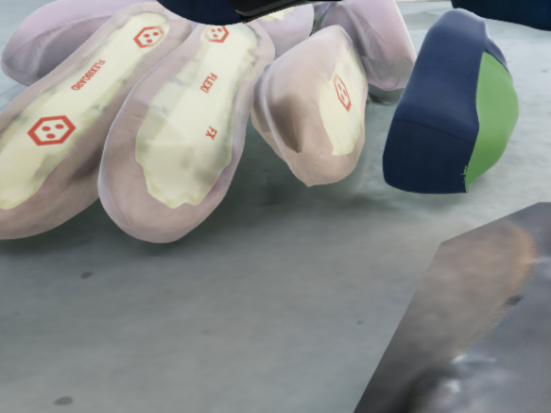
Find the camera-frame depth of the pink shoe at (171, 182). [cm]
About 76.2 cm from the camera.
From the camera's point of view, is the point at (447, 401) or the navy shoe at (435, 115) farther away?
That would be the navy shoe at (435, 115).
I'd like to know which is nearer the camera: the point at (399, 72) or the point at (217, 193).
The point at (217, 193) is nearer the lens.
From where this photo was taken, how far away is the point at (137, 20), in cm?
I'd say 90.6 cm.
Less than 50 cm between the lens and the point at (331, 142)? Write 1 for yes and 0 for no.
0
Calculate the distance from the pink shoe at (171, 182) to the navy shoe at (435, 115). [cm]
It comes to 18.1 cm.
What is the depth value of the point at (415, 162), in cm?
I'd say 77.5 cm.
